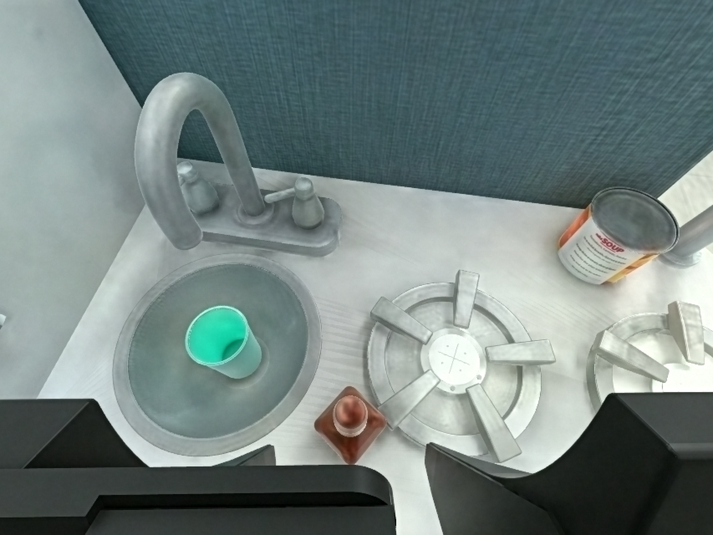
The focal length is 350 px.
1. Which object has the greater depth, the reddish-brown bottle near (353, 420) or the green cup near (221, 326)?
green cup
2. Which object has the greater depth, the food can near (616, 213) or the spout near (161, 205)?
food can
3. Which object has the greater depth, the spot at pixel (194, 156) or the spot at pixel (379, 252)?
spot at pixel (194, 156)
